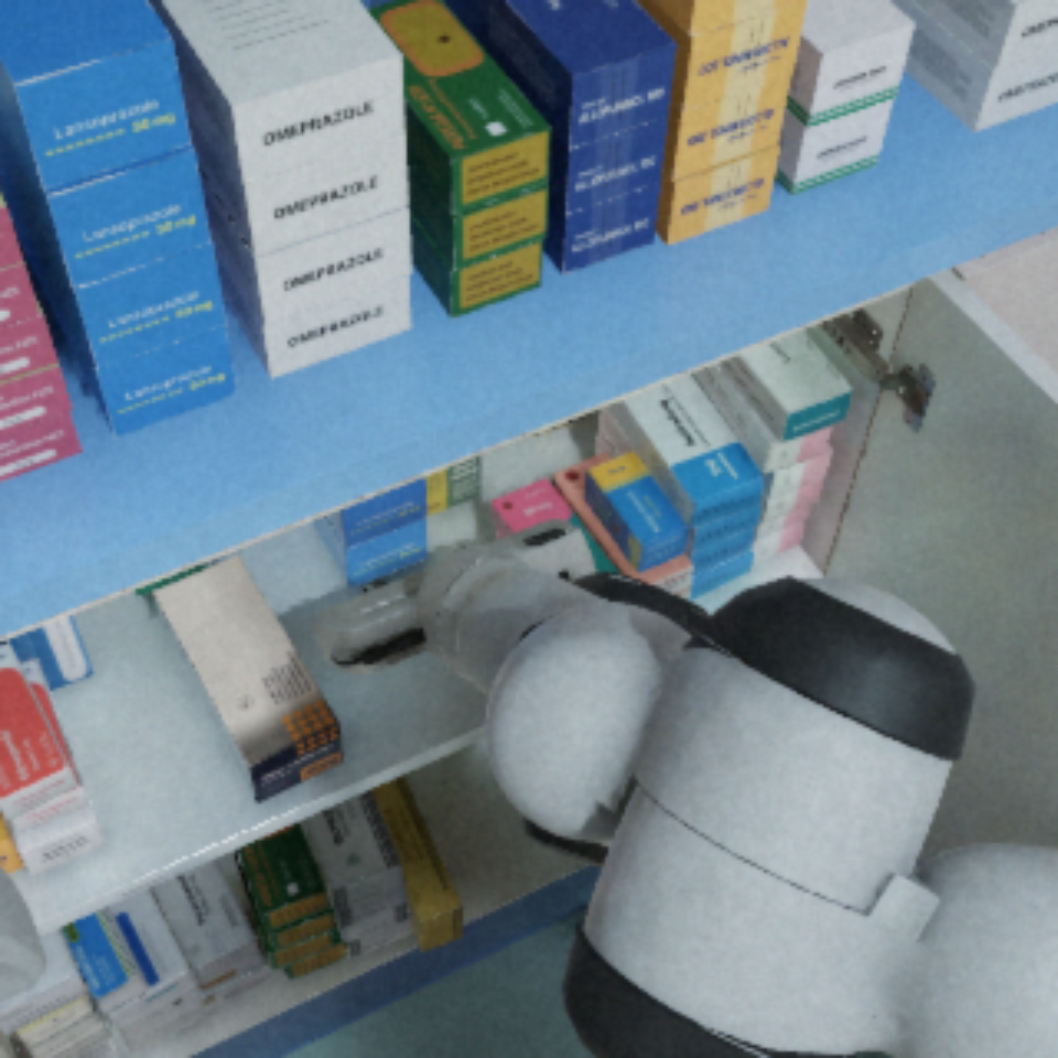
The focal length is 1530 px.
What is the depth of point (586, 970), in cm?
59.7
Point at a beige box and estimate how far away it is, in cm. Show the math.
Position in the image: (292, 712)
Opposite edges: (195, 572), (306, 780)
Size in pixels = sqrt((306 - 195)**2 + (780 - 572)**2) = 236 px
Physical size ~ 19.5 cm
Depth = focal length * physical size / size in pixels = 1530 * 19.5 / 236 = 126.4 cm
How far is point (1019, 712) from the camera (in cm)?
113.1
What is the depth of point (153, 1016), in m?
1.394
